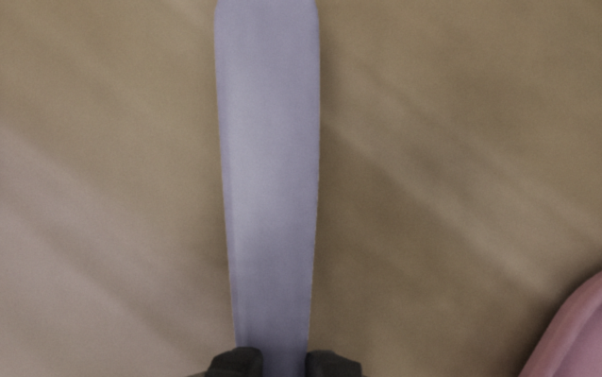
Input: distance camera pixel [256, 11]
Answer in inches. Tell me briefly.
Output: Estimated at 4.5 in.
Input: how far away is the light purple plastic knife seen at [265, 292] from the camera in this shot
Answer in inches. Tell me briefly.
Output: 4.5 in.
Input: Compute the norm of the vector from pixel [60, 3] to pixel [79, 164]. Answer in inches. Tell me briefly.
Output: approx 1.7 in
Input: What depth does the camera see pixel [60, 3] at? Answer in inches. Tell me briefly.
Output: Looks like 6.3 in.
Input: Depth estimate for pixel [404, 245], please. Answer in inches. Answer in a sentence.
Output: Pixel [404, 245] sits about 6.5 in away.
